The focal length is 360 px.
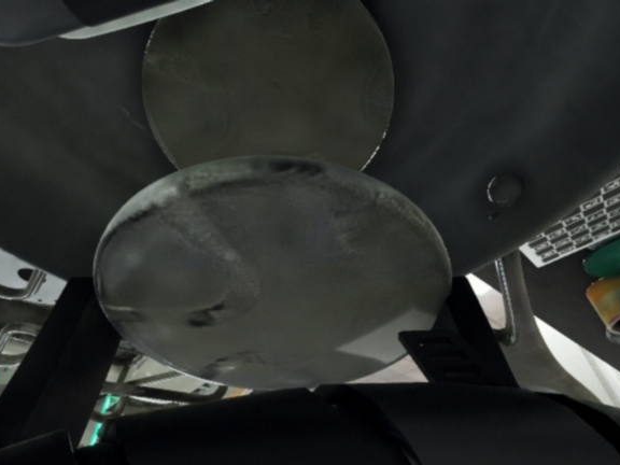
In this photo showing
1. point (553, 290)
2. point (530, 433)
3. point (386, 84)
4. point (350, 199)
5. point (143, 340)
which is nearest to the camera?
point (530, 433)

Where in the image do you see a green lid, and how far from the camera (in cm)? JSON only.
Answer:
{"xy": [615, 250], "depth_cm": 50.9}

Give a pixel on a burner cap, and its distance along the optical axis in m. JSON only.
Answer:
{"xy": [329, 281], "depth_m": 0.078}

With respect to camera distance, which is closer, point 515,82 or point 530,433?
point 530,433

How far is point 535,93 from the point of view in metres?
0.12

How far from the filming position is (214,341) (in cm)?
9.2

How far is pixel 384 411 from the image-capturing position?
24 millimetres

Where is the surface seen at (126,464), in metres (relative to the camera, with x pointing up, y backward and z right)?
(-0.014, -0.021, -0.011)

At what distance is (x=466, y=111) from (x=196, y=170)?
0.357ft

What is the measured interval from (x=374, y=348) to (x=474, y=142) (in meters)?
0.09

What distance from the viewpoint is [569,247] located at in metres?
0.48

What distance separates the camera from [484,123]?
0.13 metres

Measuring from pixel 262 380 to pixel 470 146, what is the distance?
110mm

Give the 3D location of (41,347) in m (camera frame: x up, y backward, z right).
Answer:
(-0.023, -0.070, -0.054)

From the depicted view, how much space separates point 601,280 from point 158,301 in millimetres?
669

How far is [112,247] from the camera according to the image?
0.229 ft

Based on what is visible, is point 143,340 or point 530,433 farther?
point 143,340

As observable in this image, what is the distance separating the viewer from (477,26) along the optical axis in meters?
0.12

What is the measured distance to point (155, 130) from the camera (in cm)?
12.3
